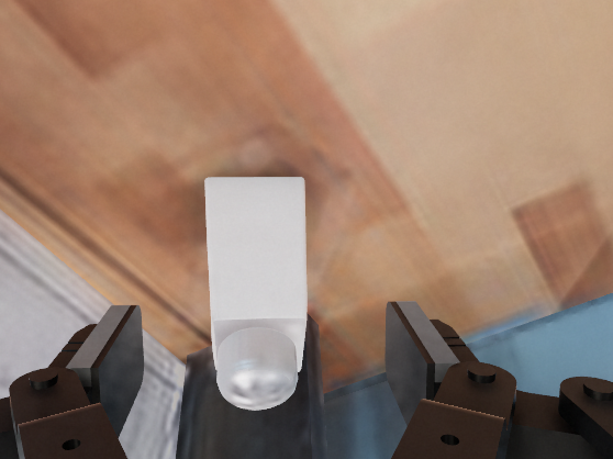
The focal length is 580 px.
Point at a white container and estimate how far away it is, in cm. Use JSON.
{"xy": [258, 215], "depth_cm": 18.4}
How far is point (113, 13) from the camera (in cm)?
16.1
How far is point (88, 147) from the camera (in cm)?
19.0
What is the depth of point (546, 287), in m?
0.24
